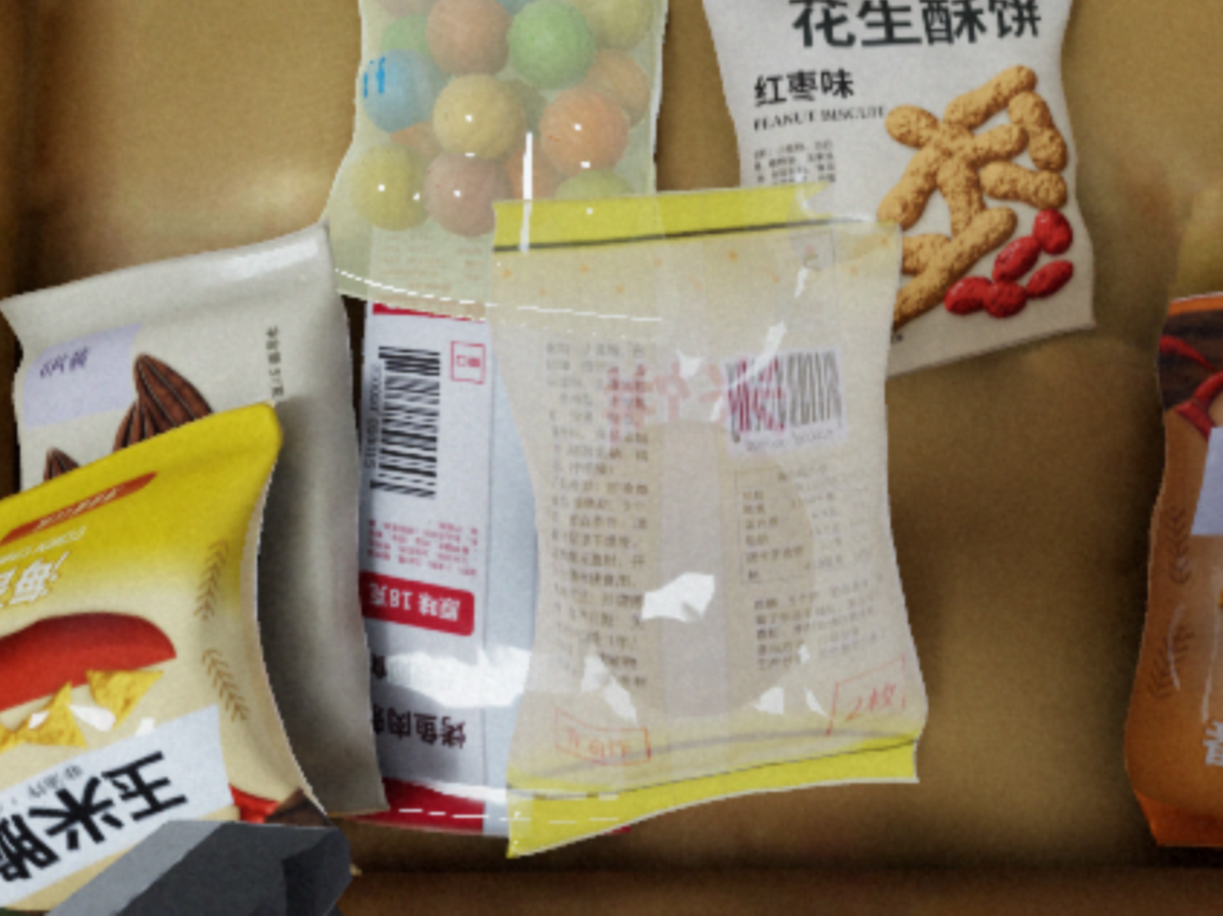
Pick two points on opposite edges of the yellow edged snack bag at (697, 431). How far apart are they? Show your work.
Real size ≈ 12.4 cm
Endpoints: (684, 191), (718, 799)
Apparent size = √((718 − 684)² + (799 − 191)²) = 609 px
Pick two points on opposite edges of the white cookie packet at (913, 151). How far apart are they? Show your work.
Real size ≈ 6.9 cm
Endpoints: (740, 159), (1075, 144)
Apparent size = √((1075 − 740)² + (159 − 144)²) = 335 px
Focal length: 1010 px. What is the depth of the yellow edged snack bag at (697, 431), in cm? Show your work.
Distance from the camera = focal length × real size ÷ apparent size = 1010 × 12.4 ÷ 609 = 20.6 cm
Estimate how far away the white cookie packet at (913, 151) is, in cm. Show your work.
Distance from the camera = focal length × real size ÷ apparent size = 1010 × 6.9 ÷ 335 = 20.8 cm
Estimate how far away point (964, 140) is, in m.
0.20
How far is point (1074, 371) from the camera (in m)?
0.22
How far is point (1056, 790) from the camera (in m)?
0.22
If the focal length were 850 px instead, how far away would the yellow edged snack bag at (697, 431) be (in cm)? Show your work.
Distance from the camera = focal length × real size ÷ apparent size = 850 × 12.4 ÷ 609 = 17.3 cm
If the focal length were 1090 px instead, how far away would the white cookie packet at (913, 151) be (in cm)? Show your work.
Distance from the camera = focal length × real size ÷ apparent size = 1090 × 6.9 ÷ 335 = 22.5 cm
